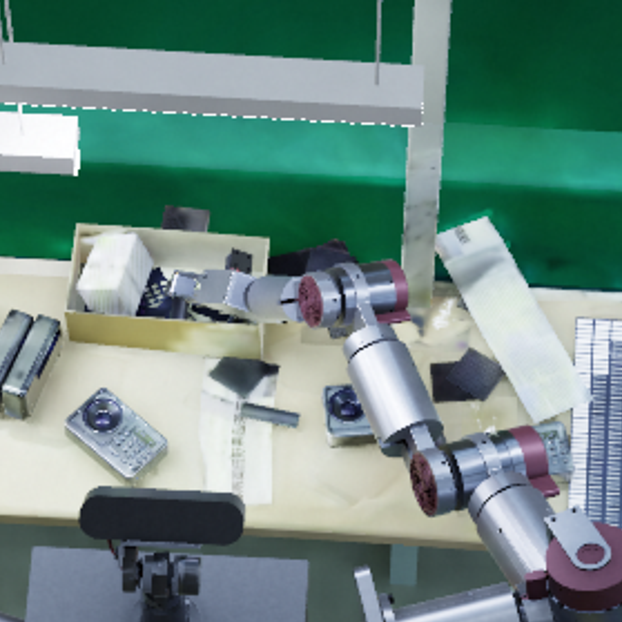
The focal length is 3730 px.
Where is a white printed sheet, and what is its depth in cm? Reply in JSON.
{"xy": [250, 449], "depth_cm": 435.9}
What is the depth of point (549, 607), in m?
3.745
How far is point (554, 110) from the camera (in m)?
4.602
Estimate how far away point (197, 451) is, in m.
4.355
